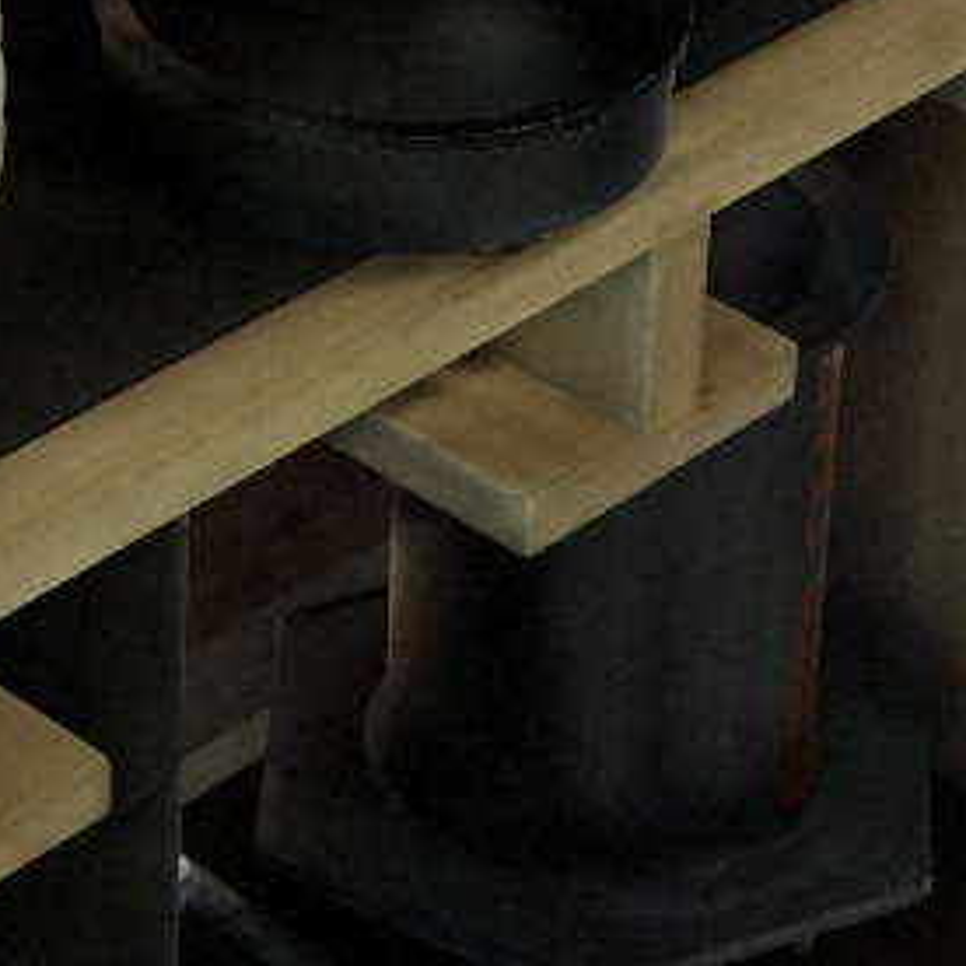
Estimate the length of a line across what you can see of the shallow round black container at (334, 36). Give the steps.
True size: about 6.8 cm
Opposite edges: (101, 47), (686, 47)
Size in the image = 686 - 101 = 585 px
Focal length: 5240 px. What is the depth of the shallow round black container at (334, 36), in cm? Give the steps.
Depth = focal length * true size / size in the image = 5240 * 6.8 / 585 = 60.9 cm
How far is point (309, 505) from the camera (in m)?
0.782
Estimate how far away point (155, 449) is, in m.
0.570
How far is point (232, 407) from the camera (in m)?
0.577
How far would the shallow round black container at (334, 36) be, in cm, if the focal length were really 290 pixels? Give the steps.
Depth = focal length * true size / size in the image = 290 * 6.8 / 585 = 3.4 cm
